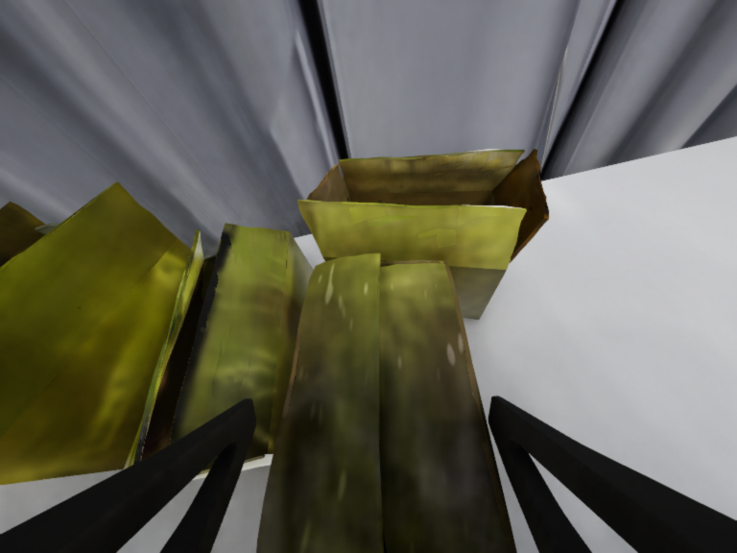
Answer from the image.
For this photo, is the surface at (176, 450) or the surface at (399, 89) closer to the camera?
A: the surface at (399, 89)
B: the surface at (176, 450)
B
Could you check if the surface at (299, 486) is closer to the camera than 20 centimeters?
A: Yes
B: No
A
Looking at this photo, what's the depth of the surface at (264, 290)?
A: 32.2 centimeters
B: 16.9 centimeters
B
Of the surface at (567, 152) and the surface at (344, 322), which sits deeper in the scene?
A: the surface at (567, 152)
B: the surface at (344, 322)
A
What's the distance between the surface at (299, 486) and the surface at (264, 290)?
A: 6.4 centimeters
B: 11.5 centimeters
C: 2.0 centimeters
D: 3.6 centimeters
B
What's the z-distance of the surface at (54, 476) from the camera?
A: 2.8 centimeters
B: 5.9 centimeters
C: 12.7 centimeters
C
